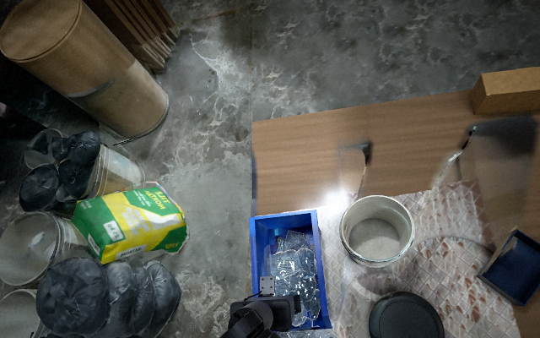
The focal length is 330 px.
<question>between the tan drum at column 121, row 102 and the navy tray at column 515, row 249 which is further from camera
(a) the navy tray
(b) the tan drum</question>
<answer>b</answer>
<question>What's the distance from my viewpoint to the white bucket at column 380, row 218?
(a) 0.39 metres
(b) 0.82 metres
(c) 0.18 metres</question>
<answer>b</answer>
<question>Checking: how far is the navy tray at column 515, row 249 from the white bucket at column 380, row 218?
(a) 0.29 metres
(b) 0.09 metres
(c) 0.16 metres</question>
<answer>a</answer>
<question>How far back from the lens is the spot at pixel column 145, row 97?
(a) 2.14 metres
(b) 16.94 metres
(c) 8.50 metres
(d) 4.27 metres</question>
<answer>a</answer>
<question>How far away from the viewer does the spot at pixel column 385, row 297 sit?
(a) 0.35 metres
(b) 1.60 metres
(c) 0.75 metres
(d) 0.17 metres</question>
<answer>c</answer>
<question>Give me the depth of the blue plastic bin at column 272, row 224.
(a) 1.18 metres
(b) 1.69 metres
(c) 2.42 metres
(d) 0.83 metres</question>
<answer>d</answer>
